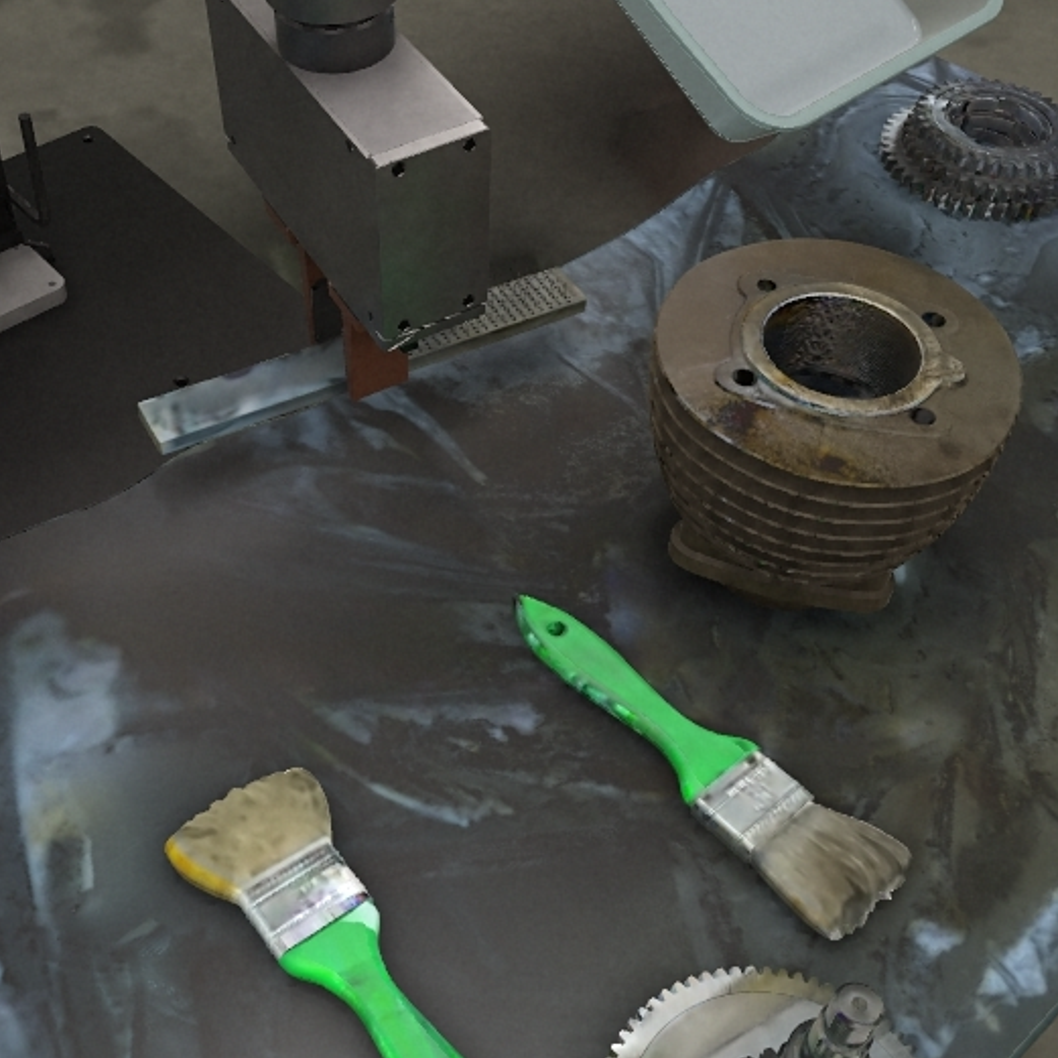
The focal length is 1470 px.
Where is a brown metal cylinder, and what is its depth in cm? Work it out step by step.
Position in the image: (860, 390)
Edges: (829, 608), (839, 240)
Size in the image = √((839 − 829)² + (608 − 240)²) = 368 px
True size ≈ 14.4 cm
Distance from the camera = focal length × true size / size in the image = 1470 × 14.4 / 368 = 57.5 cm
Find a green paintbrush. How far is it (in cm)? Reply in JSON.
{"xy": [236, 862], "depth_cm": 50.0}
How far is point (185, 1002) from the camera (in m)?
0.480
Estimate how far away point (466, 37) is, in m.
2.224
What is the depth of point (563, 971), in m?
0.490
